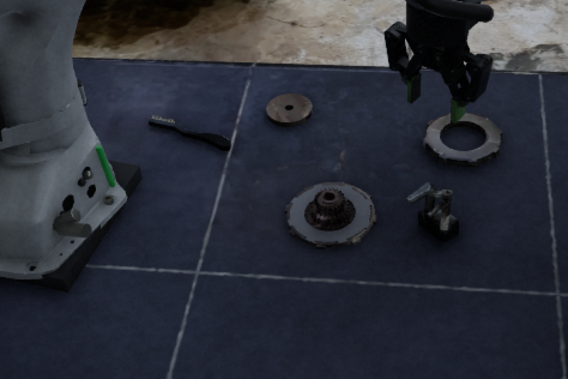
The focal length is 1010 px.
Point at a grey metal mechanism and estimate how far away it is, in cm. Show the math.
Location: (433, 223)
Endpoints: (423, 184), (449, 238)
Apparent span = sqrt((449 - 423)^2 + (238 - 184)^2) = 60 px
Actual span: about 7.2 cm
Distance = focal length * actual span / apparent span = 1010 * 7.2 / 60 = 121.2 cm
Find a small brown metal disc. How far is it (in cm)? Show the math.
Location: (301, 109)
Endpoints: (266, 110), (312, 110)
Apparent span = 312 - 266 = 46 px
Actual span: about 6.6 cm
Distance = focal length * actual span / apparent span = 1010 * 6.6 / 46 = 144.9 cm
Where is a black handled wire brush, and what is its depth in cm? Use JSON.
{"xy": [227, 146], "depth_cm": 135.7}
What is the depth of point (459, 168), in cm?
130.9
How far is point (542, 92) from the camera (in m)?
1.416
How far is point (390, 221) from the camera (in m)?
1.245
